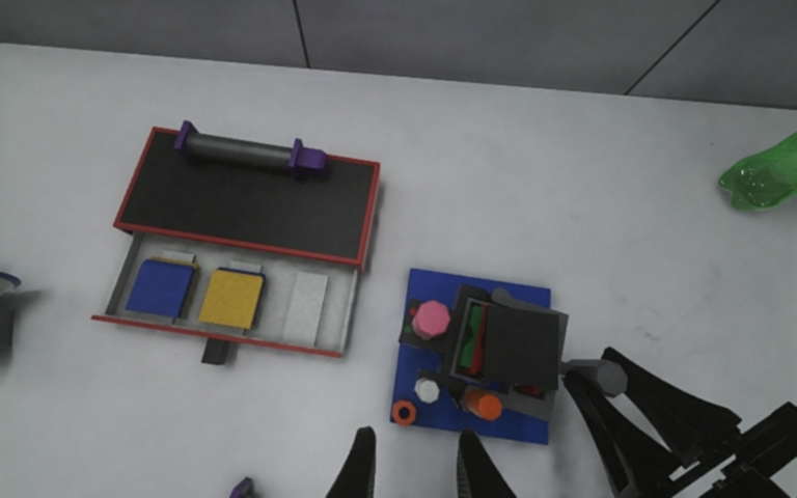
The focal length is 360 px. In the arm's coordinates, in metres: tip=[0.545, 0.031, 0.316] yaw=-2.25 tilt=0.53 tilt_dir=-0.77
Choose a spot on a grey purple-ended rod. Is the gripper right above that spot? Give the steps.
Grey purple-ended rod: at (238, 151)
Where the gripper would land: (392, 394)
Error right in the image ≈ -0.148 m
Error up in the image ≈ 0.216 m
Image right, in the arm's axes = (cos(yaw), sin(yaw)) = (cos(-2.25), sin(-2.25)) = (-0.628, -0.778)
Image up, in the arm's axes = (-sin(yaw), cos(yaw)) = (0.778, -0.628)
Move = error right * image right + error up * image up = -0.148 * (-0.628, -0.778) + 0.216 * (0.778, -0.628) = (0.261, -0.021) m
Target = tip + move = (0.545, 0.031) + (0.261, -0.021) = (0.806, 0.010) m
Distance to move = sqrt(0.261^2 + (-0.021)^2) = 0.262 m
Lined up (within 0.02 m)? 0.262 >= 0.02, so no
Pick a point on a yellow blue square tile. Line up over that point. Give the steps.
Yellow blue square tile: at (241, 299)
Where the gripper would land: (392, 394)
Error right in the image ≈ -0.144 m
Error up in the image ≈ 0.087 m
Image right, in the arm's axes = (cos(yaw), sin(yaw)) = (cos(-2.25), sin(-2.25)) = (-0.628, -0.778)
Image up, in the arm's axes = (-sin(yaw), cos(yaw)) = (0.778, -0.628)
Move = error right * image right + error up * image up = -0.144 * (-0.628, -0.778) + 0.087 * (0.778, -0.628) = (0.158, 0.057) m
Target = tip + move = (0.545, 0.031) + (0.158, 0.057) = (0.703, 0.088) m
Distance to move = sqrt(0.158^2 + 0.057^2) = 0.168 m
Lined up before moving (within 0.02 m)? 0.168 >= 0.02, so no
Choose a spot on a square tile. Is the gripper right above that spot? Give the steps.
Square tile: at (162, 293)
Where the gripper would land: (392, 394)
Error right in the image ≈ -0.218 m
Error up in the image ≈ 0.091 m
Image right, in the arm's axes = (cos(yaw), sin(yaw)) = (cos(-2.25), sin(-2.25)) = (-0.628, -0.778)
Image up, in the arm's axes = (-sin(yaw), cos(yaw)) = (0.778, -0.628)
Move = error right * image right + error up * image up = -0.218 * (-0.628, -0.778) + 0.091 * (0.778, -0.628) = (0.208, 0.112) m
Target = tip + move = (0.545, 0.031) + (0.208, 0.112) = (0.753, 0.143) m
Distance to move = sqrt(0.208^2 + 0.112^2) = 0.236 m
Lined up (within 0.02 m)? 0.236 >= 0.02, so no
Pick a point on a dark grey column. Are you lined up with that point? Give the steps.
Dark grey column: at (524, 347)
Where the gripper would land: (392, 394)
Error right in the image ≈ 0.077 m
Error up in the image ≈ 0.040 m
Image right, in the arm's axes = (cos(yaw), sin(yaw)) = (cos(-2.25), sin(-2.25)) = (-0.628, -0.778)
Image up, in the arm's axes = (-sin(yaw), cos(yaw)) = (0.778, -0.628)
Move = error right * image right + error up * image up = 0.077 * (-0.628, -0.778) + 0.040 * (0.778, -0.628) = (-0.017, -0.085) m
Target = tip + move = (0.545, 0.031) + (-0.017, -0.085) = (0.528, -0.054) m
Distance to move = sqrt((-0.017)^2 + (-0.085)^2) = 0.087 m
Lined up (within 0.02 m)? 0.087 >= 0.02, so no
